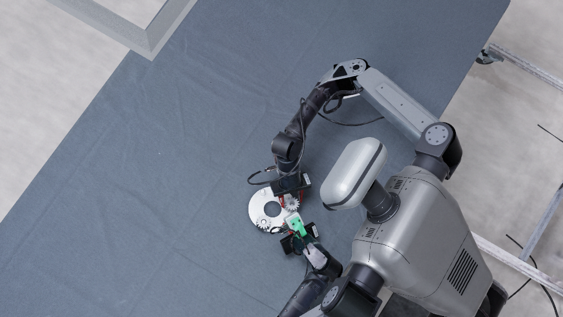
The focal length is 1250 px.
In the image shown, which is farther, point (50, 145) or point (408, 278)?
point (50, 145)

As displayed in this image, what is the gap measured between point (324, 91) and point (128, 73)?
0.654 m

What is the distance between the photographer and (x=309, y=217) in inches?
138.93

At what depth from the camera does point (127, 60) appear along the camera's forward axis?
3.702m

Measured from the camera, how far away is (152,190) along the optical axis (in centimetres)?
354.4

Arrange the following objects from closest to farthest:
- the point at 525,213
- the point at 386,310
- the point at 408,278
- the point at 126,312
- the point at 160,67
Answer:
the point at 408,278 → the point at 126,312 → the point at 160,67 → the point at 386,310 → the point at 525,213

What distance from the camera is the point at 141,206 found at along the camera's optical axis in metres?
3.523

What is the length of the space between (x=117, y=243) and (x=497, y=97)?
1.829 m

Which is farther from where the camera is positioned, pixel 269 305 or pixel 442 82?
pixel 442 82

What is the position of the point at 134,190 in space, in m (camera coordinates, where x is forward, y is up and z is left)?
(3.541, -0.091, 0.418)

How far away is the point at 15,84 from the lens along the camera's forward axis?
4.649 m

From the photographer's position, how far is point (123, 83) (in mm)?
3672

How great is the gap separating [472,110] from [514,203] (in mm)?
396

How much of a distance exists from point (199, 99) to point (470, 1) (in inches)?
35.03

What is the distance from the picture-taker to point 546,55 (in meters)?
4.782

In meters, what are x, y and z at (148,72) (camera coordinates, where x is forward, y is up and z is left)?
(3.690, 0.255, 0.393)

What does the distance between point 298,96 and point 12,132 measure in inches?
53.94

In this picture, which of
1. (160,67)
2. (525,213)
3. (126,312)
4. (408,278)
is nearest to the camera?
(408,278)

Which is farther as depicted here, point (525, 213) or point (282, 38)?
point (525, 213)

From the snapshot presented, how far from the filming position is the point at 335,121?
11.460 ft

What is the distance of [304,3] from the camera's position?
3.801 metres

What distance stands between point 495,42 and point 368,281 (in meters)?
1.929

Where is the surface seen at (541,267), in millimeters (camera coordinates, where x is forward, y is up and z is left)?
(4444, -387, -928)
